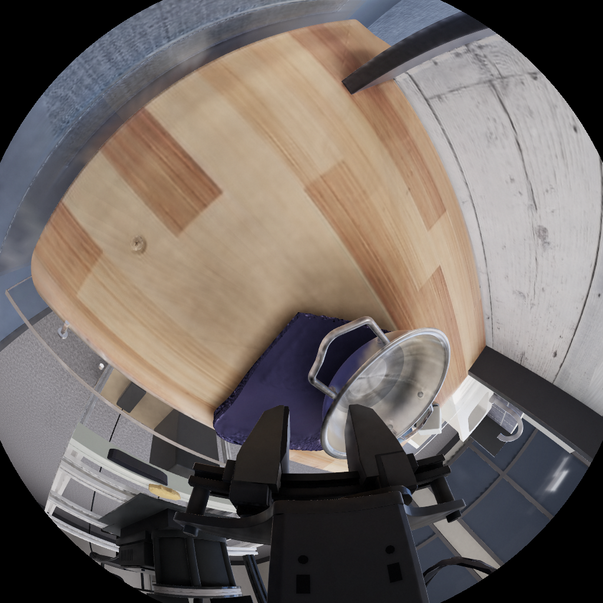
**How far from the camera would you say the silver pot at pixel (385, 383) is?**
Roughly 0.151 m.

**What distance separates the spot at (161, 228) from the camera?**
0.086 m.

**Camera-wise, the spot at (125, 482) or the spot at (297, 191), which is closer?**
Should be the spot at (297, 191).

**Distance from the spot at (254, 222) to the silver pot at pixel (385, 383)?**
It's about 0.136 m.

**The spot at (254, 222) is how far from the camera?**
Somewhere near 0.101 m.

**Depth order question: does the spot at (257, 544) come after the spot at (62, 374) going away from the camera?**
no

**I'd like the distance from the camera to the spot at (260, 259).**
0.107 m.

